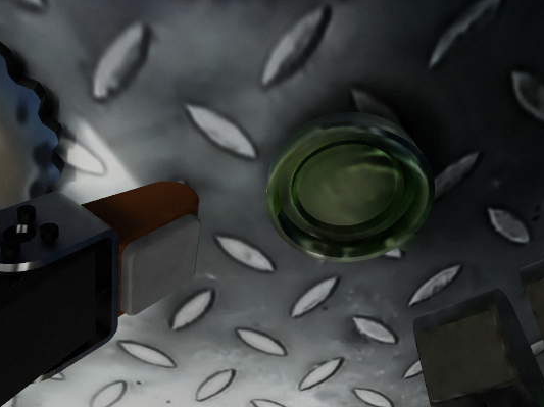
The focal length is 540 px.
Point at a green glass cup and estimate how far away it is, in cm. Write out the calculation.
Location: (311, 199)
Endpoints: (267, 187), (434, 187)
Size in pixels = 434 - 267 = 167 px
True size ≈ 5.0 cm
Depth = focal length · true size / size in pixels = 540 · 5.0 / 167 = 16.2 cm
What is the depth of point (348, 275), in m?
0.197
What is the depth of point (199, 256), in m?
0.186
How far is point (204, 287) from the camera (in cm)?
19.5
